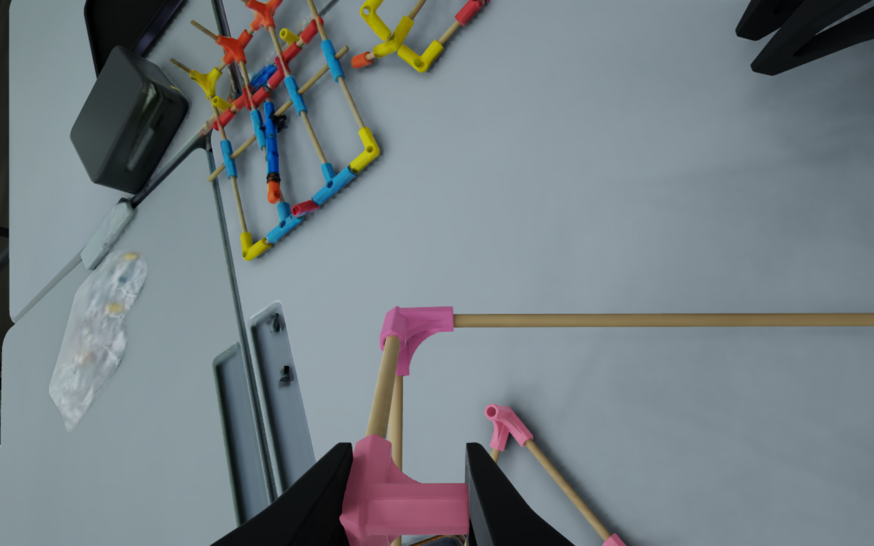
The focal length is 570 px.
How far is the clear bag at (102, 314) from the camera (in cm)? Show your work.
Actual size ≈ 20.7 cm
Edges: (68, 432), (121, 249)
Size in pixels = √((121 − 68)² + (432 − 249)²) = 191 px
Distance = focal length × actual size / size in pixels = 570 × 20.7 / 191 = 61.8 cm
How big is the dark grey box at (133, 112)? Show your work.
Actual size ≈ 15.5 cm
Edges: (96, 184), (158, 65)
Size in pixels = √((158 − 96)² + (184 − 65)²) = 134 px
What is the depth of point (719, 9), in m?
0.310
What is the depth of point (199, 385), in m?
0.505
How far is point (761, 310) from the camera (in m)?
0.270
